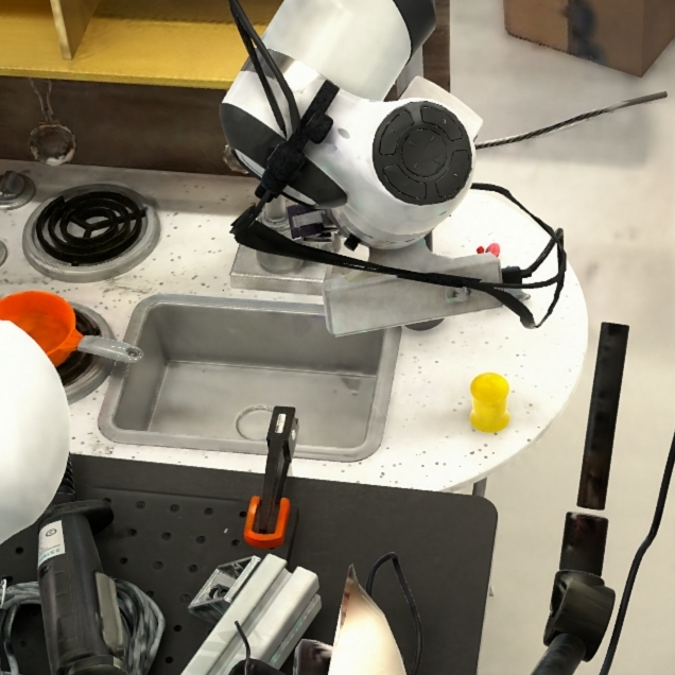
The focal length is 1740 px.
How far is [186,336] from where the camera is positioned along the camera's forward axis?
166.2cm

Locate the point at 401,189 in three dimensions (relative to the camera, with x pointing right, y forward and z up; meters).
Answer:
(0.042, 1.144, 0.097)

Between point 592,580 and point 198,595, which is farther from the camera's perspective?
point 198,595

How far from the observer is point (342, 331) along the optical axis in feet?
4.309

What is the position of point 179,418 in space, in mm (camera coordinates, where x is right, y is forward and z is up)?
(-147, 1630, -76)

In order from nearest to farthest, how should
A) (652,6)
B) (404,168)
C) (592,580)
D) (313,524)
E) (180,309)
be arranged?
(592,580) < (404,168) < (313,524) < (180,309) < (652,6)

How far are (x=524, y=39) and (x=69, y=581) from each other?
1.868 m

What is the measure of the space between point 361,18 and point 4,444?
0.529 meters

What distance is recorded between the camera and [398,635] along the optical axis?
1181mm

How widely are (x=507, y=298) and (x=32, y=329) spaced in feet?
1.636

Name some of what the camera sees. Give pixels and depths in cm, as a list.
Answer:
- hob knob (7, 187): 174.9 cm
- yellow cylinder (495, 404): 148.4 cm
- hanging ladle (54, 137): 170.0 cm

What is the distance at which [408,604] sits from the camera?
1.198 meters

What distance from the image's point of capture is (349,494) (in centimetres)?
126.9

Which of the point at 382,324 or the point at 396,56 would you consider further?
the point at 382,324

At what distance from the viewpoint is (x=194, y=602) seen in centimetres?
118.6

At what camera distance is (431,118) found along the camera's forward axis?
1.147 meters

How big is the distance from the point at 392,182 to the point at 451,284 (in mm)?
164

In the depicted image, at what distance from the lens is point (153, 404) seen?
5.389 feet
